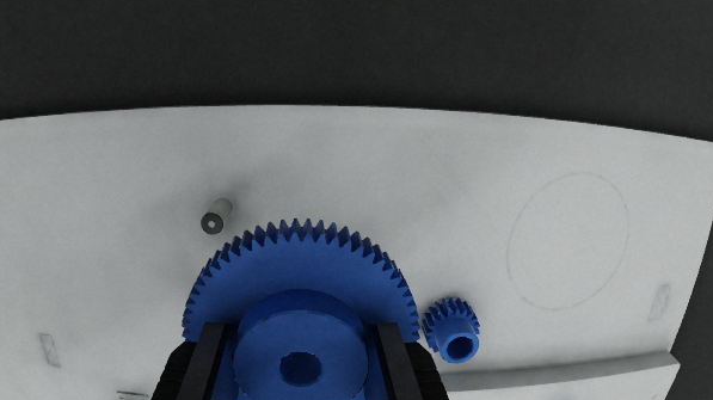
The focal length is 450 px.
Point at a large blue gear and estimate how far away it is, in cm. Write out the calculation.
Location: (287, 334)
Opposite edges: (234, 373), (389, 256)
Span in pixels = √((389 - 234)² + (373 - 256)²) = 194 px
Physical span ≈ 4.7 cm
Distance = focal length × physical span / span in pixels = 450 × 4.7 / 194 = 10.9 cm
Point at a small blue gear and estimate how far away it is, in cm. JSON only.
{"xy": [449, 327], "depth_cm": 16.0}
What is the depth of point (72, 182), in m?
0.162
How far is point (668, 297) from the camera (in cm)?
17.2
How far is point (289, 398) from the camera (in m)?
0.107
